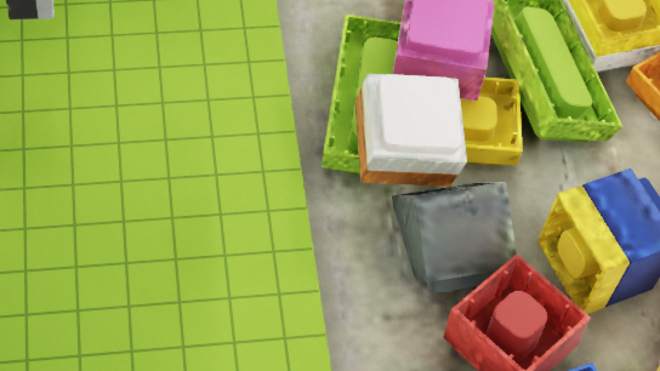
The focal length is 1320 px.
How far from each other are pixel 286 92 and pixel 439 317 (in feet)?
0.326

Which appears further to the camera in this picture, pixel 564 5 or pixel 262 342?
pixel 564 5

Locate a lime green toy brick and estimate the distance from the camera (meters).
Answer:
[567, 87], 0.476 meters

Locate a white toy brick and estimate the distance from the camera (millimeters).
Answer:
(403,118), 430 millimeters

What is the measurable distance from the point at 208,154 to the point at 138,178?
0.026 meters

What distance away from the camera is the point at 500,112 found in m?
0.483

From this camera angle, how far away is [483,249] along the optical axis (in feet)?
1.437

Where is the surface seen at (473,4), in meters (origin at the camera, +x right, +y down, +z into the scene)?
(0.051, -0.064, 0.468)

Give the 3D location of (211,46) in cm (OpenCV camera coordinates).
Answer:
(-4.4, -5.1, 48.5)

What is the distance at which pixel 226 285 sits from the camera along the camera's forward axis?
432 mm

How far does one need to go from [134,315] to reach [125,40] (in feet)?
0.370

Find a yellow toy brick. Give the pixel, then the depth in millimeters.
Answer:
(597, 3), 503 millimeters

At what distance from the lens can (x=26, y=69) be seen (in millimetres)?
472

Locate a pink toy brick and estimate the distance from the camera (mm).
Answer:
(433, 20), 463 mm

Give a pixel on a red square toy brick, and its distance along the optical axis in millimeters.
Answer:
[513,329], 416 millimeters

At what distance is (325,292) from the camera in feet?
1.457

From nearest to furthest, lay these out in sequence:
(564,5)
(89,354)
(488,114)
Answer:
(89,354) < (488,114) < (564,5)

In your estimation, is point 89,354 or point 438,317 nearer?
point 89,354

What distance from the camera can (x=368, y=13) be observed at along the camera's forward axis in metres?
0.511

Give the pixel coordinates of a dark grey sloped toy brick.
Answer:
[461, 241]

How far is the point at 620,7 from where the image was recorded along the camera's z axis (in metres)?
0.492

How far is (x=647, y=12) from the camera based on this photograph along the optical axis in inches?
19.78

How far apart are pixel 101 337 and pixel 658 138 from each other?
217 mm
